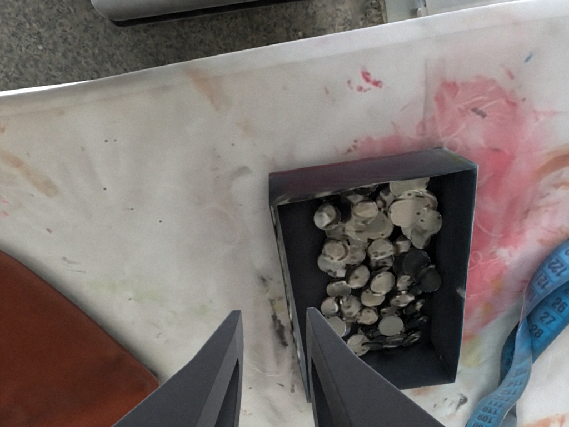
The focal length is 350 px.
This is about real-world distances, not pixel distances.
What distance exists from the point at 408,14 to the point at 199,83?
0.71 m

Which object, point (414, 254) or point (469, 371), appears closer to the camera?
point (414, 254)

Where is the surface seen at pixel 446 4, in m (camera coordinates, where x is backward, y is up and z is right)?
(-0.516, 0.308, 0.239)

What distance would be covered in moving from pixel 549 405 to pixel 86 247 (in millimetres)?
317

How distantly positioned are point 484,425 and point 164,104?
0.937ft

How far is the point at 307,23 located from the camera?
0.86 metres

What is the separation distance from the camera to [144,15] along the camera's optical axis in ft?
2.30

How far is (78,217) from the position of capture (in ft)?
0.56

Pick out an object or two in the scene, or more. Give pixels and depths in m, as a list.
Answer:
- shiny round disc (333, 248): 0.174 m

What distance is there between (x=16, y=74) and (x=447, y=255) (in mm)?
1105

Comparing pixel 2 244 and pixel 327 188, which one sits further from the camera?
pixel 2 244

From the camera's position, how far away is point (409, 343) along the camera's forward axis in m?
0.21

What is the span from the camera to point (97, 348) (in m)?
0.20

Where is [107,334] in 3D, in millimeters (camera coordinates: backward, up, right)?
(-199, -69, -100)

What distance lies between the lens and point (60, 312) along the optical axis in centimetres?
18.5

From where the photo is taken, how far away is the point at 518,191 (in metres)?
0.17

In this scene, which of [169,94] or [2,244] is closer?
[169,94]

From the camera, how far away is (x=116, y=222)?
17.3 cm
